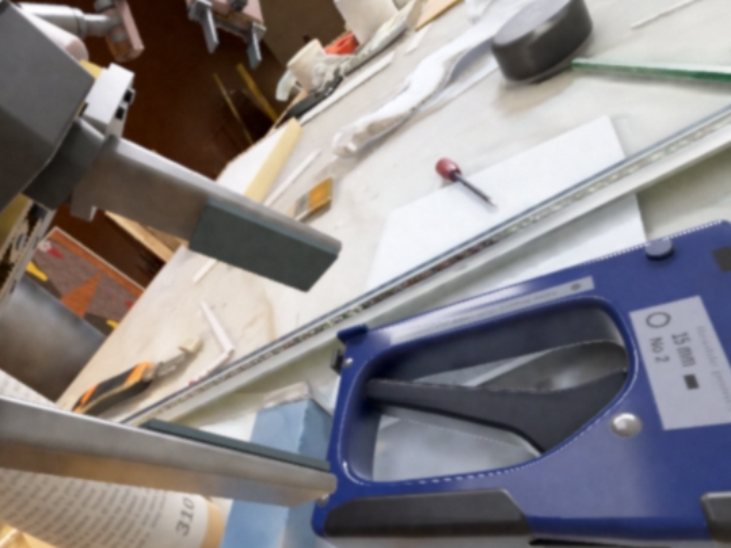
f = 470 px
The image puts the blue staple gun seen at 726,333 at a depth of 16.4 cm.
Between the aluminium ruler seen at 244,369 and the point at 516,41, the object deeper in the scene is the point at 516,41.
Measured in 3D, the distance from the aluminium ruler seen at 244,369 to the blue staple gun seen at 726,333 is 27.1 cm.
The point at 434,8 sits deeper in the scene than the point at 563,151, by 46.8 cm.
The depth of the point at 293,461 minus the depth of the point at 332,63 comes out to -79.1 cm.
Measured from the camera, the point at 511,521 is 15.2 cm away.
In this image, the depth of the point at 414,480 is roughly 17.9 cm.
